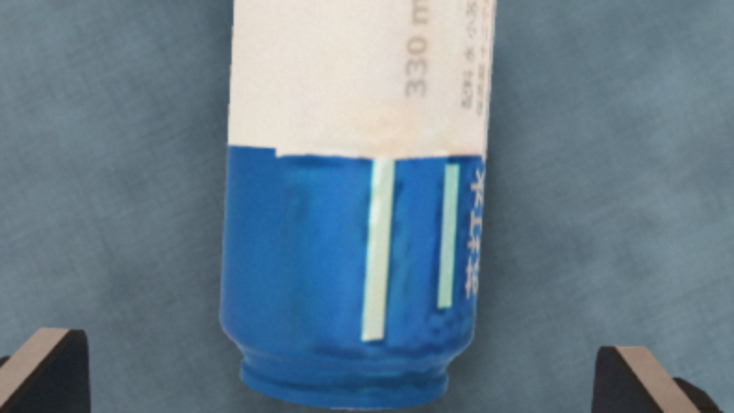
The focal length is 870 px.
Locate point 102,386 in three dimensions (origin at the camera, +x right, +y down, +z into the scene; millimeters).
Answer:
(-80, 55, 263)

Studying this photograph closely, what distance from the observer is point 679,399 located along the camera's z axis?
0.123 m

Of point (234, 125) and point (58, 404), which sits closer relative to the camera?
point (58, 404)

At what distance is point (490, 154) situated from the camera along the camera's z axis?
258 millimetres

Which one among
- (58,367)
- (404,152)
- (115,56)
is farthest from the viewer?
(115,56)

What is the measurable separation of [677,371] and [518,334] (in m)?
0.049

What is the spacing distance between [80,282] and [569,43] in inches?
6.39

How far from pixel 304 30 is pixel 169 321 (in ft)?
0.366

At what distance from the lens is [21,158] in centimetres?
25.7

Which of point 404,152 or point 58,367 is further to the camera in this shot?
point 404,152

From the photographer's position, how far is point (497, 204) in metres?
0.259

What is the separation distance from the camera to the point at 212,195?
258 millimetres

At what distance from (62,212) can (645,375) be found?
0.610 feet

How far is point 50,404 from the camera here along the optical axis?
12.8cm

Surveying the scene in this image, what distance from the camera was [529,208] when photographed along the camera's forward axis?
0.851 ft

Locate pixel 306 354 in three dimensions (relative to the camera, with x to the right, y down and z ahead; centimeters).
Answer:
(-1.4, 3.3, 19.6)

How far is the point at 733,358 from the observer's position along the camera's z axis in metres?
0.263

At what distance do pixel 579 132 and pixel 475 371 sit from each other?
0.254 ft

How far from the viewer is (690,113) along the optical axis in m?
0.257

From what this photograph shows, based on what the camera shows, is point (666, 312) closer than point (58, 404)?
No

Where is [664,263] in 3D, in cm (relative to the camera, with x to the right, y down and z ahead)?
(8.8, 1.7, 26.1)

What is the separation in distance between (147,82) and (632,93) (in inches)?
5.64

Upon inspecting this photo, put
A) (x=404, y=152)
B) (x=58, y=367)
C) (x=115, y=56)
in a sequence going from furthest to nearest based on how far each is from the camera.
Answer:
(x=115, y=56)
(x=404, y=152)
(x=58, y=367)
